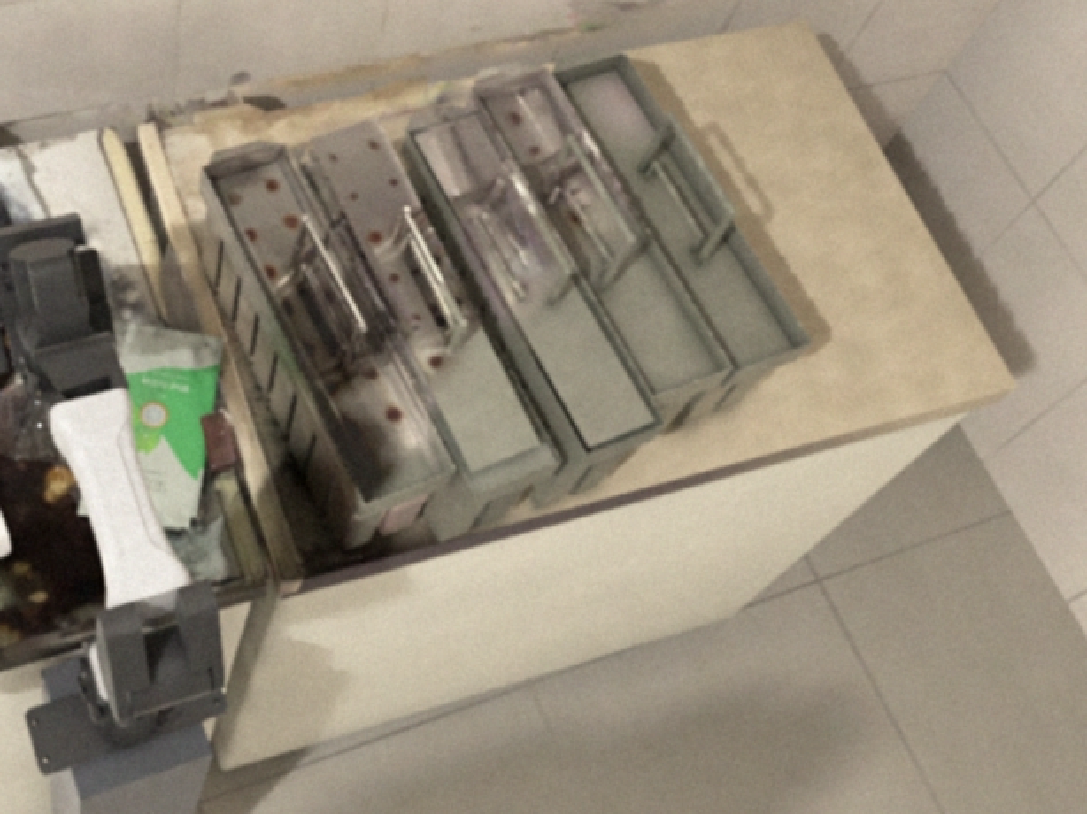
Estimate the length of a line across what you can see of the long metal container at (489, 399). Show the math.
Actual span ≈ 40.5 cm
Edges: (341, 129), (505, 457)
Span in pixels = √((505 - 341)² + (457 - 129)²) = 367 px
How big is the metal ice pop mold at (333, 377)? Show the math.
Actual span ≈ 46.3 cm
Edges: (222, 148), (405, 526)
Span in pixels = √((405 - 222)² + (526 - 148)²) = 420 px
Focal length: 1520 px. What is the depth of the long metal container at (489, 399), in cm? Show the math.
Distance from the camera = focal length × actual span / span in pixels = 1520 × 40.5 / 367 = 167.7 cm
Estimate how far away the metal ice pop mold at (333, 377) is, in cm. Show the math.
Distance from the camera = focal length × actual span / span in pixels = 1520 × 46.3 / 420 = 167.6 cm
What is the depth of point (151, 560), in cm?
117.5
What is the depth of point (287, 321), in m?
1.616
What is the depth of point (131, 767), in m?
1.532
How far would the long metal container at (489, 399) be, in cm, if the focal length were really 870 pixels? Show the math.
Distance from the camera = focal length × actual span / span in pixels = 870 × 40.5 / 367 = 96.0 cm
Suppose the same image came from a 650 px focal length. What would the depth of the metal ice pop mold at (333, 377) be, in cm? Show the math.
Distance from the camera = focal length × actual span / span in pixels = 650 × 46.3 / 420 = 71.7 cm
